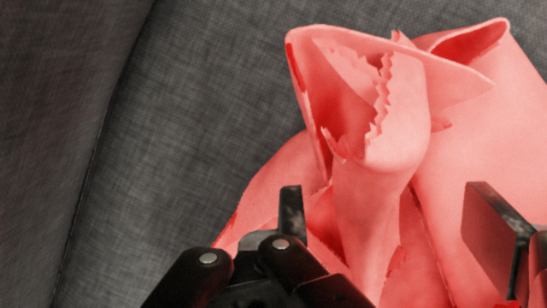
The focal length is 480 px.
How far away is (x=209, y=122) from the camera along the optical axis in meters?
0.259

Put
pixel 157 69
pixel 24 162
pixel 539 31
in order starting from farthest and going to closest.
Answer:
pixel 157 69
pixel 539 31
pixel 24 162

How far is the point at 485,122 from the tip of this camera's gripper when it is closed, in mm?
68

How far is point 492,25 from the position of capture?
170 mm

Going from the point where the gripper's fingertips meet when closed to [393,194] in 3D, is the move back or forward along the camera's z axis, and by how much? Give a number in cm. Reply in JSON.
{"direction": "back", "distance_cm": 3.0}

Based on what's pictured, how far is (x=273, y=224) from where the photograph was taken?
24.3 centimetres

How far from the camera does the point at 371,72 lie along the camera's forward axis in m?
0.125

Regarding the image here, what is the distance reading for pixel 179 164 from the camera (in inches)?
10.57

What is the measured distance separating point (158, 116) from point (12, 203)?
0.083 metres

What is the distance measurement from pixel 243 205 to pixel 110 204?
0.313ft

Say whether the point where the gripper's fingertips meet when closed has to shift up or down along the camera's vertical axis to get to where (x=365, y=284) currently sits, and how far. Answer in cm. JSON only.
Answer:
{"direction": "down", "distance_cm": 2.9}

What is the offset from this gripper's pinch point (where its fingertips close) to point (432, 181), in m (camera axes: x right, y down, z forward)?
(0.029, -0.006, 0.035)

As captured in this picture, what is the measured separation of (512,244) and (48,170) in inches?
7.80

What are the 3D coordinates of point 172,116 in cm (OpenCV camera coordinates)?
(-5.4, -2.0, 25.9)

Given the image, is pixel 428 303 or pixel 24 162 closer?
pixel 24 162

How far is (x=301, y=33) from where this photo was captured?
0.123 metres

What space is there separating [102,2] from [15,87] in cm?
4.9

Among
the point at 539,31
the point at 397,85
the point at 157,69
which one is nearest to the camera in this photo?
the point at 397,85

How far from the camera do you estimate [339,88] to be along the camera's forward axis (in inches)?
5.96

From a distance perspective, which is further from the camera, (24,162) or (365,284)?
(24,162)

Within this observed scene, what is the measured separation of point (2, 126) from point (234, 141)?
118 millimetres

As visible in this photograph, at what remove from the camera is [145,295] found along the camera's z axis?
29.7 cm

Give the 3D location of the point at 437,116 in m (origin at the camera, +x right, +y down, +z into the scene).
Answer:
(0.046, -0.010, 0.135)

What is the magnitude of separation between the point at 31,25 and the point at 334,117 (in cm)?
10.3

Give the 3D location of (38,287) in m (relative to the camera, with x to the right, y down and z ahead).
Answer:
(-0.138, 0.078, 0.284)

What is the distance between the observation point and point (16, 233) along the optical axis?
22.7cm

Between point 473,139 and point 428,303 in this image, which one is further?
point 428,303
